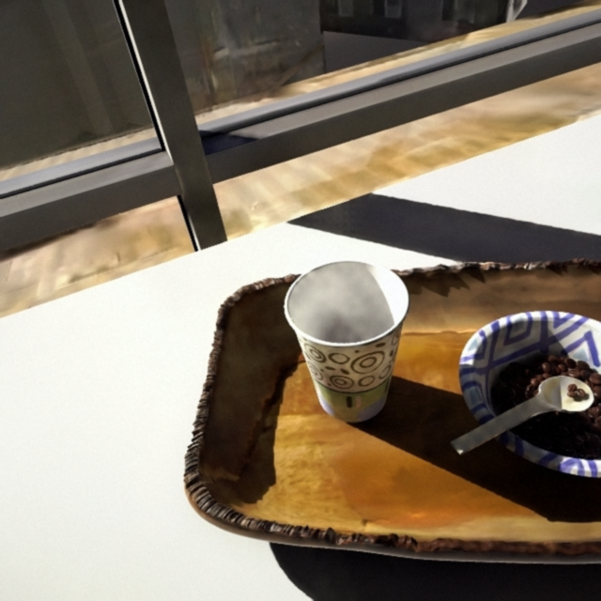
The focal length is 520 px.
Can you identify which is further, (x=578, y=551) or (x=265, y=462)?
(x=265, y=462)

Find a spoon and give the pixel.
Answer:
(547, 399)

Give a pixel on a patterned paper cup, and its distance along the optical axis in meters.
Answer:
(351, 305), 0.425 meters

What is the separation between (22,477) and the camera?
447 mm

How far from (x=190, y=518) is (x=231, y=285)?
10.54 inches

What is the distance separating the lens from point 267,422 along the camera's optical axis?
438 mm

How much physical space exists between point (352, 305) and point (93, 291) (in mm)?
345

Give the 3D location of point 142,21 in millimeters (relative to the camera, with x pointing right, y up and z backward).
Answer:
(-176, 311, -582)

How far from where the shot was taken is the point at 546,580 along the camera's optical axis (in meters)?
0.346

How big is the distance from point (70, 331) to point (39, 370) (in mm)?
55

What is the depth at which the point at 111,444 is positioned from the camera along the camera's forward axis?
1.512 ft

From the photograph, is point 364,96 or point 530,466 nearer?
point 530,466

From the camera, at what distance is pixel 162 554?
387 mm

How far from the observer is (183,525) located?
40.1 cm

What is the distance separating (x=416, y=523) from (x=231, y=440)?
5.94 inches

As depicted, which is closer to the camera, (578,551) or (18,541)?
(578,551)

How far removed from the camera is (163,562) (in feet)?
1.257

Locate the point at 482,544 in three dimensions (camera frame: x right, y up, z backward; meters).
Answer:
(0.109, -0.147, -0.315)

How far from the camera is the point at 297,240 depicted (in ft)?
2.104
